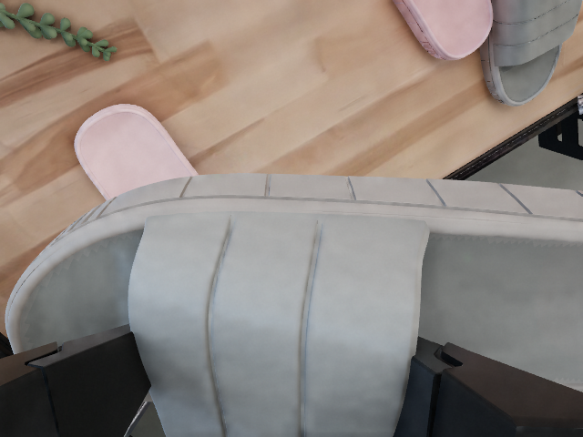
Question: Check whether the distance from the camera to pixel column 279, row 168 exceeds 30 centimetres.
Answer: yes

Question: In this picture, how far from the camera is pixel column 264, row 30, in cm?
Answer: Roughly 35.9 centimetres from the viewpoint.

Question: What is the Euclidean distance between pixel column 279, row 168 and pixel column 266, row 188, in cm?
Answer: Close to 30.8 centimetres.

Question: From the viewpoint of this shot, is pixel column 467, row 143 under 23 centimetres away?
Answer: no

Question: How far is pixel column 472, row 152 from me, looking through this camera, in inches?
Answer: It's roughly 19.6 inches from the lens.

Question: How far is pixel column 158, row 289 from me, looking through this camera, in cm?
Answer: I'd say 9.6 centimetres.

